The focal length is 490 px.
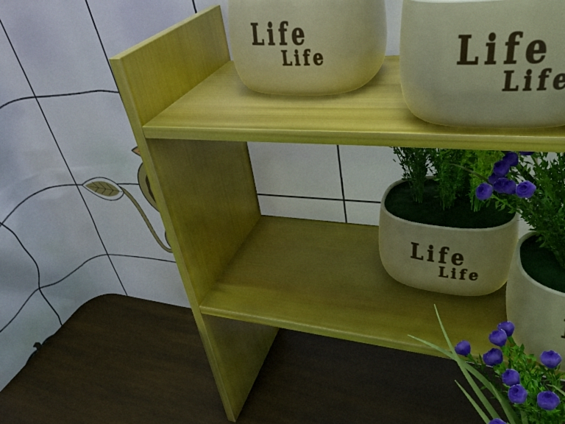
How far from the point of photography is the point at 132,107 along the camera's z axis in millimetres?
338

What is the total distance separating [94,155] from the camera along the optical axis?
60.0 cm

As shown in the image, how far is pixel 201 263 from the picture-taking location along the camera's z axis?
0.438 metres

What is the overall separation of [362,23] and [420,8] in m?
0.069

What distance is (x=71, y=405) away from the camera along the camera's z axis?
58.7 centimetres

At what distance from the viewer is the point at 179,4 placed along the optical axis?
17.60 inches

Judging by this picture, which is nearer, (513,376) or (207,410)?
(513,376)

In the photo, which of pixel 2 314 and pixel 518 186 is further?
pixel 2 314

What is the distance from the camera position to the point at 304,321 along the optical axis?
0.407m

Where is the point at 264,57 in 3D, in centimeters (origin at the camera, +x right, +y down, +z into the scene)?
(-1.2, -10.6, 33.9)

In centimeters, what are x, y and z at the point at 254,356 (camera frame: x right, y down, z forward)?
(-3.2, 16.6, 56.8)

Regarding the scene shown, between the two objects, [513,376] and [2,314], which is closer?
[513,376]

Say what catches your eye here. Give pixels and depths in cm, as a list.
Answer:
- purple flowered plant (544, 407): 23.9 cm

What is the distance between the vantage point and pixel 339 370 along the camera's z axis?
56.7cm

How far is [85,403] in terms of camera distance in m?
0.587

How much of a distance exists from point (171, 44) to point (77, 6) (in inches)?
7.20

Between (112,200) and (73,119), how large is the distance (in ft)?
0.373

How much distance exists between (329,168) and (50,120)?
1.125 ft
